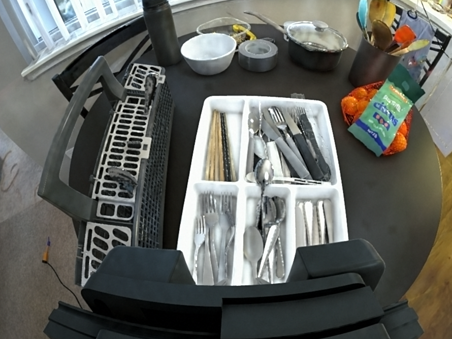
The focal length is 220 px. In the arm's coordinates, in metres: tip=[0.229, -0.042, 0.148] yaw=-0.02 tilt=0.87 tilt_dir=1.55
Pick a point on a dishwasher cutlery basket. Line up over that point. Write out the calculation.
Dishwasher cutlery basket: at (112, 226)
Spot straight below the gripper: (243, 281)
Gap right in the image ≈ -0.176 m
Gap up in the image ≈ 0.062 m
Image right, in the arm's axes = (cos(yaw), sin(yaw)) = (cos(-0.02), sin(-0.02)) = (1.000, -0.020)
Image up, in the arm's axes = (-sin(yaw), cos(yaw)) = (0.020, 1.000)
Move = gap right × image right + gap up × image up = -0.176 × (1.000, -0.020) + 0.062 × (0.020, 1.000) = (-0.175, 0.066) m
Goal = tip + move = (0.229, -0.042) + (-0.175, 0.066) = (0.054, 0.024) m
Distance to move = √((-0.175)² + 0.066²) = 0.187 m
Lined up already (within 0.02 m)? 0.187 ≥ 0.02, so no
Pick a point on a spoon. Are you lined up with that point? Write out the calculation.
Spoon: at (265, 178)
Spot straight below the gripper: (243, 281)
Gap right in the image ≈ 0.045 m
Gap up in the image ≈ 0.173 m
Image right, in the arm's axes = (cos(yaw), sin(yaw)) = (cos(-0.02), sin(-0.02)) = (1.000, -0.020)
Image up, in the arm's axes = (-sin(yaw), cos(yaw)) = (0.020, 1.000)
Move = gap right × image right + gap up × image up = 0.045 × (1.000, -0.020) + 0.173 × (0.020, 1.000) = (0.048, 0.172) m
Goal = tip + move = (0.229, -0.042) + (0.048, 0.172) = (0.277, 0.130) m
Distance to move = √(0.048² + 0.172²) = 0.179 m
Lined up (within 0.02 m)? 0.179 ≥ 0.02, so no
